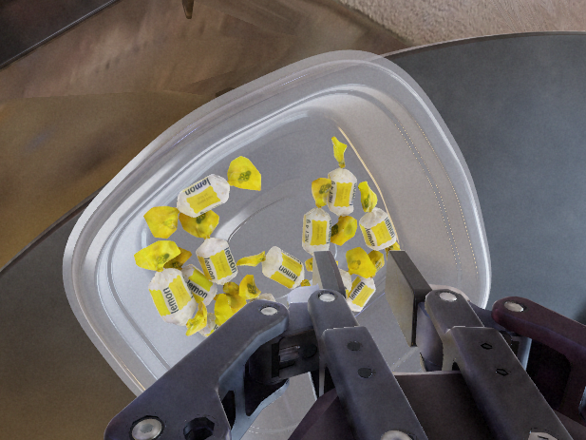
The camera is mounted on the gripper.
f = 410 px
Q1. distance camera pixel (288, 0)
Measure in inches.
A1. roughly 34 in

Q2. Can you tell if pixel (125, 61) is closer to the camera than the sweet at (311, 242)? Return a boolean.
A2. false

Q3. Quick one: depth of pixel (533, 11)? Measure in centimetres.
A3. roughly 102 cm

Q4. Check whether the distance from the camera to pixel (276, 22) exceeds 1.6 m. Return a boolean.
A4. false

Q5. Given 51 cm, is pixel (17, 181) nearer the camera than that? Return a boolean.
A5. false

